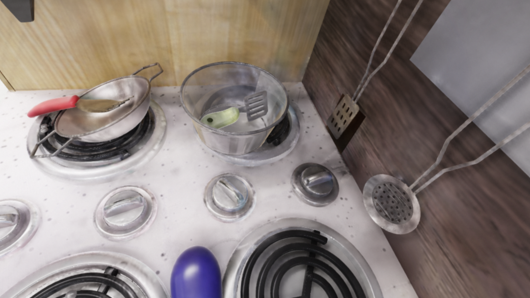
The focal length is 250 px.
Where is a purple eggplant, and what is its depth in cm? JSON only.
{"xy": [198, 286], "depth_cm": 16.6}
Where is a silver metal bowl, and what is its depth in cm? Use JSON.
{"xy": [126, 114], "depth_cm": 21.2}
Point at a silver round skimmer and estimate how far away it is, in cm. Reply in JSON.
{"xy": [376, 213], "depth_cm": 23.3}
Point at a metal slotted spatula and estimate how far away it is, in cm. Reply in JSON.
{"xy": [351, 106], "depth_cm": 25.6}
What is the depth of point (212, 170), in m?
0.27
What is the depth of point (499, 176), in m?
0.15
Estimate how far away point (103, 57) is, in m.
0.29
